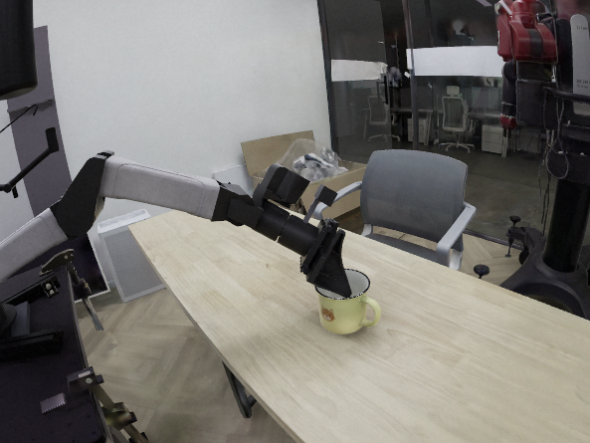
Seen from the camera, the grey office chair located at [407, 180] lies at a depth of 50.3 inches.
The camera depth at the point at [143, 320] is 68.2 inches.
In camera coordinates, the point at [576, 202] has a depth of 42.4 inches.
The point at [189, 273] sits 31.8 inches from the camera.
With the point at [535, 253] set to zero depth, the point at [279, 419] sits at -41.3 inches.
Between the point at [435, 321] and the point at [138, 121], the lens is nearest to the point at [435, 321].
